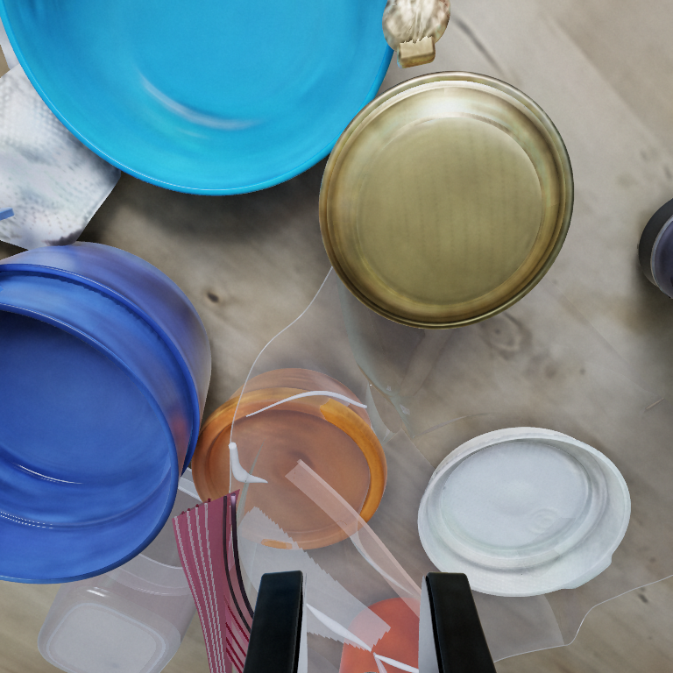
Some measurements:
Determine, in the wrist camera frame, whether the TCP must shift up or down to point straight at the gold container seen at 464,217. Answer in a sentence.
Head up to aim at the gold container seen at 464,217.
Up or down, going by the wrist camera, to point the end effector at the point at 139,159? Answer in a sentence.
Move up in the image.
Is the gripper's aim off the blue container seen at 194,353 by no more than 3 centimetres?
No
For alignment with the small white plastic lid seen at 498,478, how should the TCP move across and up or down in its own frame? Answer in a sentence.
Aligning the claw with the small white plastic lid seen at 498,478 in the gripper frame takes 7 centimetres right and 7 centimetres down.
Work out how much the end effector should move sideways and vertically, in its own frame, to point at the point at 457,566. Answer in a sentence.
In the gripper's own frame, pointing the fingers straight at the point at 457,566 calls for a shift of 6 centimetres right and 12 centimetres down.
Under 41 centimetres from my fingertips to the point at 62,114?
Yes
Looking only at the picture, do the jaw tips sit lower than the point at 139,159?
Yes.
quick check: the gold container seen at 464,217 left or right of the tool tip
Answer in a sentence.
Pretty sure it's right.
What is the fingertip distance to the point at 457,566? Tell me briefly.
About 21 centimetres from the point at 457,566.
